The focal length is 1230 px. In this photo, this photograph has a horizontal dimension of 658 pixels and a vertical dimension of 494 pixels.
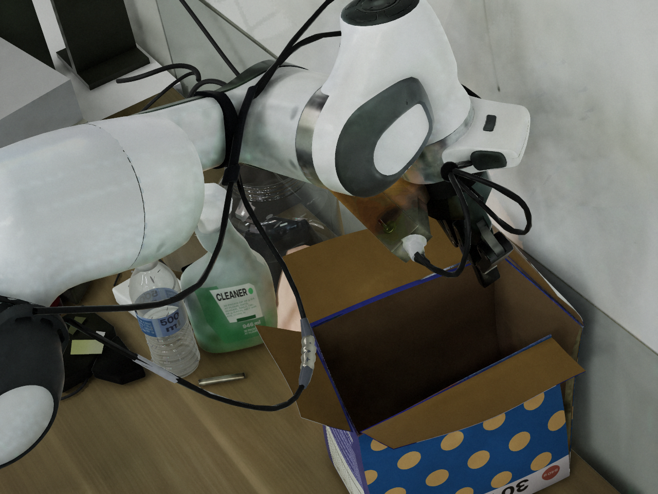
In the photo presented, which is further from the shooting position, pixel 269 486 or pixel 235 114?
pixel 269 486

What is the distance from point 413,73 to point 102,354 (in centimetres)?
80.0

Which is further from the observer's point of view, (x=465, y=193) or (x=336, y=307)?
(x=336, y=307)

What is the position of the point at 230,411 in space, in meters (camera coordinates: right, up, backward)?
(-0.127, -0.213, -1.596)

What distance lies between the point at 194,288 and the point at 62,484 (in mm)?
691

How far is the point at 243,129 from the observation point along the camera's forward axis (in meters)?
1.058

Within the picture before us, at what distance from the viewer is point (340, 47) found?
1.041 metres

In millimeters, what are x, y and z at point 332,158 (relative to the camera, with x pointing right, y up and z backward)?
(3, 73, -1016)

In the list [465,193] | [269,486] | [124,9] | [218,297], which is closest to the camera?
[465,193]

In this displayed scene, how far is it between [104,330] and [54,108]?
0.445 m

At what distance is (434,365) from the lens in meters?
1.495

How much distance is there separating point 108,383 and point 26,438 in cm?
87.0

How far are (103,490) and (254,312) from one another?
299 millimetres

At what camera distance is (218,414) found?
62.83 inches

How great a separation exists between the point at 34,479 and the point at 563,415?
2.185ft

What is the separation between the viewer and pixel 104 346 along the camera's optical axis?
169.6cm

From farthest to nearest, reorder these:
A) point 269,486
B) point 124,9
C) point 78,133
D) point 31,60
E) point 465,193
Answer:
1. point 124,9
2. point 31,60
3. point 269,486
4. point 465,193
5. point 78,133

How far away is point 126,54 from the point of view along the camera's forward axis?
226.9 cm

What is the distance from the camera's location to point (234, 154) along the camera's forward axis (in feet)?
3.446

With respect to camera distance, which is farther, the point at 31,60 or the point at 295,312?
the point at 31,60

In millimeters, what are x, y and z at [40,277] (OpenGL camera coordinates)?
(-192, -20, -819)

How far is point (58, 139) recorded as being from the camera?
83.9 cm

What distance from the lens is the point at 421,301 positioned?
55.76 inches
